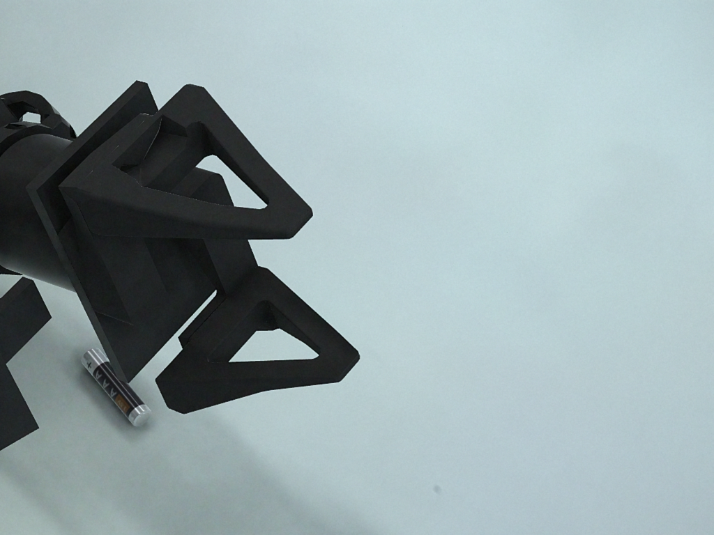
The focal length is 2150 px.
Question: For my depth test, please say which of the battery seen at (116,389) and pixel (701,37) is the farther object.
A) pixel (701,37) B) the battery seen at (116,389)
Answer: A

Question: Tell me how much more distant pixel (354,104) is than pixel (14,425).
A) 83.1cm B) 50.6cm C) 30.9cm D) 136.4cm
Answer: C

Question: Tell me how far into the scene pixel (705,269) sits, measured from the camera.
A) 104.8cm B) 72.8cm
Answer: A

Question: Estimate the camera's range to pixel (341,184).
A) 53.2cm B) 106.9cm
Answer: B

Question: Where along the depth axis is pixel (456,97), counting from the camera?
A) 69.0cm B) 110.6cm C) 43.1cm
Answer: B

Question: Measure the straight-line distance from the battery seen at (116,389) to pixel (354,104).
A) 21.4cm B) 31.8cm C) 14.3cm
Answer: A

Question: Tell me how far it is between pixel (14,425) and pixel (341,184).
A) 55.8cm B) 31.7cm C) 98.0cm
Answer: B

